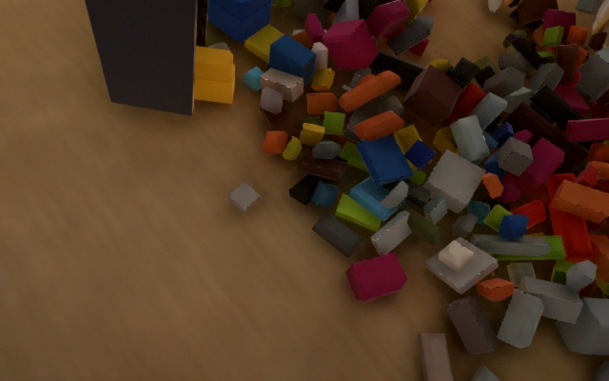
Operator: Is the point at column 348, row 106 or the point at column 38, row 353 the nearer one?
Robot: the point at column 38, row 353
Operator: How far off is the point at column 415, row 261 from the point at column 396, row 349? [cm] A rough figure will do.
Robot: That's roughly 3 centimeters.
Operator: Which sits further from the lens, the point at column 256, row 183 or the point at column 396, row 349?
Robot: The farther one is the point at column 256, row 183.
